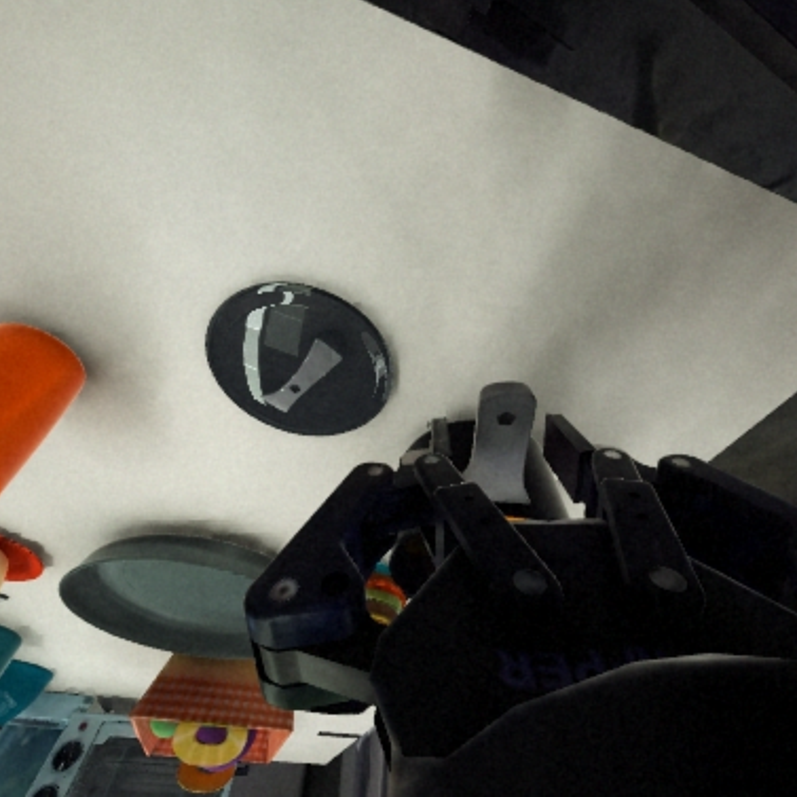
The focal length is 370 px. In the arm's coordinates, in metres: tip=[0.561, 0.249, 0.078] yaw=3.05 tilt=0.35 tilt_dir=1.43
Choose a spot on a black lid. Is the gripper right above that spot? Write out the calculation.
Black lid: pixel (284, 347)
Spot straight below the gripper: (477, 356)
Gap right in the picture ≈ -0.109 m
Gap up in the picture ≈ 0.017 m
Picture right, in the arm's axes = (cos(yaw), sin(yaw)) = (cos(3.05), sin(3.05)) = (-0.996, 0.091)
Picture up, in the arm's axes = (-sin(yaw), cos(yaw)) = (-0.091, -0.996)
Move = gap right × picture right + gap up × picture up = -0.109 × (-0.996, 0.091) + 0.017 × (-0.091, -0.996) = (0.107, -0.027) m
New position = tip + move = (0.561, 0.249) + (0.107, -0.027) = (0.668, 0.222) m
Distance to move = √(0.107² + (-0.027)²) = 0.110 m
Lined up (within 0.02 m)? 0.110 ≥ 0.02, so no
